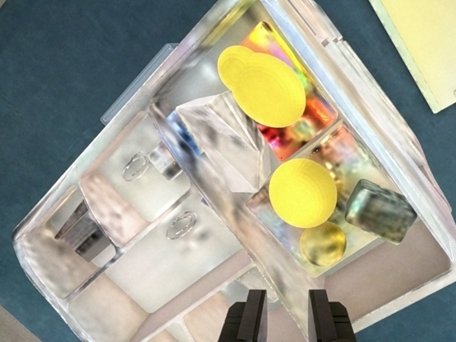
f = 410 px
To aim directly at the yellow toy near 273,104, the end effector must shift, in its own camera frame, up.
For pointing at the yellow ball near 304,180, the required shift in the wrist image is up.
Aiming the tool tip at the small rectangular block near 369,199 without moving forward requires thirty-seven millimetres to the right and thirty-eight millimetres up.
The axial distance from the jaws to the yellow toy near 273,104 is twenty-nine millimetres.
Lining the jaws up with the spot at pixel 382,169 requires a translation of forty-nine millimetres to the right and forty-seven millimetres up.
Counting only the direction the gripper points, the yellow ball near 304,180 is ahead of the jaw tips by thirty-four millimetres.
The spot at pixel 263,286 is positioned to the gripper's left.
